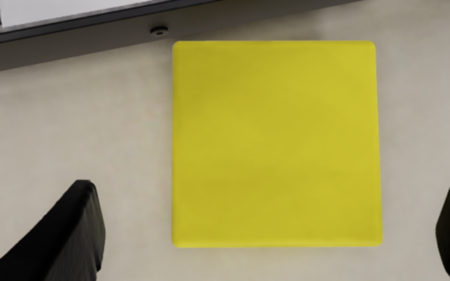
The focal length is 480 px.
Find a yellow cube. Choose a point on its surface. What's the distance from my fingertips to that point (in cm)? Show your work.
Where the fingertips would meet: at (273, 206), depth ≈ 13.8 cm
Yellow cube: at (254, 111), depth ≈ 14.1 cm
Ahead = object depth − fingertip depth = 14.1 − 13.8 = 0.3 cm
Right of the fingertips ≈ -0.5 cm
Down from the fingertips ≈ -2.7 cm
Straight-line distance = √(ahead² + right² + down²) = √(0.3² + (-0.5)² + (-2.7)²) = 2.8 cm
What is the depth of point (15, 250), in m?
0.10
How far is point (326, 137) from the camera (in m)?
0.14
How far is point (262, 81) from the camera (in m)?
0.14
